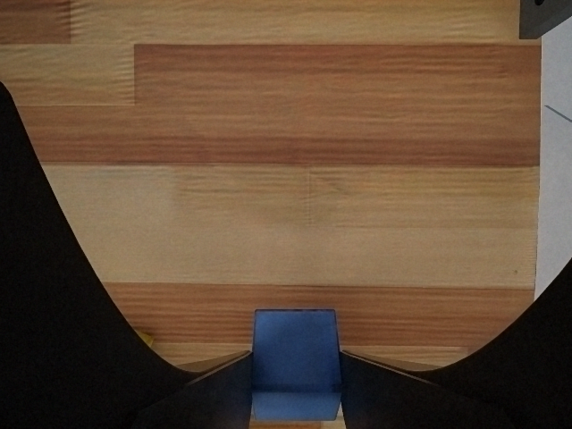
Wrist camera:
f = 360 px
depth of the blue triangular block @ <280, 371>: 11.3cm
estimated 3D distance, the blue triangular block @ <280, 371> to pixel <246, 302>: 7.2cm
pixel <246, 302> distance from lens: 18.2cm
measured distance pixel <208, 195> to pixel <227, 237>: 2.3cm
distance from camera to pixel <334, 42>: 17.5cm
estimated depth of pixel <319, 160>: 17.8cm
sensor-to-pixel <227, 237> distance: 18.1cm
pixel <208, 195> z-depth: 18.0cm
